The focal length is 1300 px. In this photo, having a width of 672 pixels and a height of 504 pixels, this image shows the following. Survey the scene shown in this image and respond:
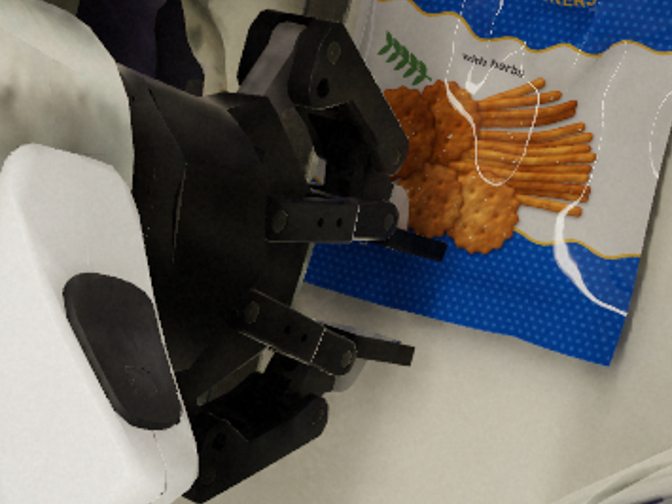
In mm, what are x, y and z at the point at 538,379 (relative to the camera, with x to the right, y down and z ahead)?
(70, 44, 451)

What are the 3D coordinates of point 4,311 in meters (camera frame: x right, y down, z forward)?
(-0.059, 0.011, 0.231)

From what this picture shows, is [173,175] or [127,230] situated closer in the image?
[127,230]

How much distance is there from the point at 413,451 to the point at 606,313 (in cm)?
8.7

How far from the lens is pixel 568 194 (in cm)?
43.0

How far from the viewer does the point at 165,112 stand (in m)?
0.29

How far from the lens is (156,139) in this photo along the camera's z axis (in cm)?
28.1

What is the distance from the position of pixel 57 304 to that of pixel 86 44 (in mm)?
63

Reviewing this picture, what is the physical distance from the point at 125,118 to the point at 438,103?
0.661ft

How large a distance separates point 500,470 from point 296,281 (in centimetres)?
12.9

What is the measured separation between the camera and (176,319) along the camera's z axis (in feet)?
0.98

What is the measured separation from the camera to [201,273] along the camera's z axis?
29.3cm

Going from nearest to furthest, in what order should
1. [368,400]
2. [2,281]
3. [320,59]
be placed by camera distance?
1. [2,281]
2. [320,59]
3. [368,400]

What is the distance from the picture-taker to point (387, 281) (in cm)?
46.5

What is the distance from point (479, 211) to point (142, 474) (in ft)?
0.77

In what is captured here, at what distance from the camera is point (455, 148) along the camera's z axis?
444 mm

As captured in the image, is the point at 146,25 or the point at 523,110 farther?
the point at 146,25

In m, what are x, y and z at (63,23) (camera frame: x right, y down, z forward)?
(-0.055, -0.046, 0.265)

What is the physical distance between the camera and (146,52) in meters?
0.84

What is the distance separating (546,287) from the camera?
1.422 ft

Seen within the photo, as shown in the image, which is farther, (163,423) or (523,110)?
(523,110)

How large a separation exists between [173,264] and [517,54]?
0.658 ft

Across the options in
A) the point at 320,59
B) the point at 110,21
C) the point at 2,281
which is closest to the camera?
the point at 2,281
